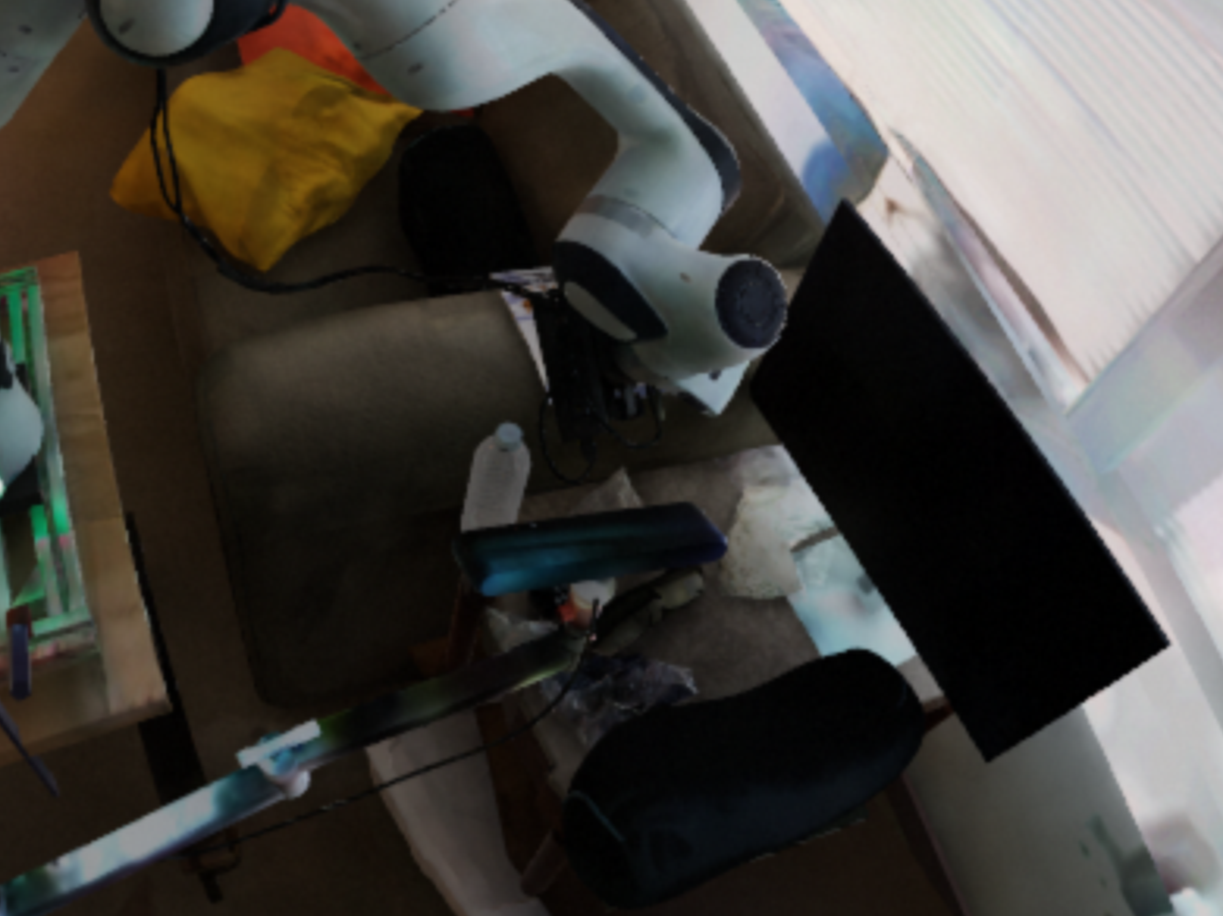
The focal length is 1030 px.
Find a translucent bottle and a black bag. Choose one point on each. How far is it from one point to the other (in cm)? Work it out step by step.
Translucent bottle: at (497, 478), depth ~ 108.5 cm
Black bag: at (666, 836), depth ~ 94.0 cm
Gap across the image ~ 39.6 cm
Depth gap = 108.5 - 94.0 = 14.5 cm
Straight-line distance = sqrt(gap across the image**2 + depth gap**2) = sqrt(39.6**2 + 14.5**2) = 42.2 cm
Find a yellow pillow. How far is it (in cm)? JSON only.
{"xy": [293, 149], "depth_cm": 142.2}
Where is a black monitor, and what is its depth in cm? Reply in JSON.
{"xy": [936, 556], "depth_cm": 112.4}
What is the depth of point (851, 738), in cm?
106.6
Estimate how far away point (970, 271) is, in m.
1.48
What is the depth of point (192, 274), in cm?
143.3
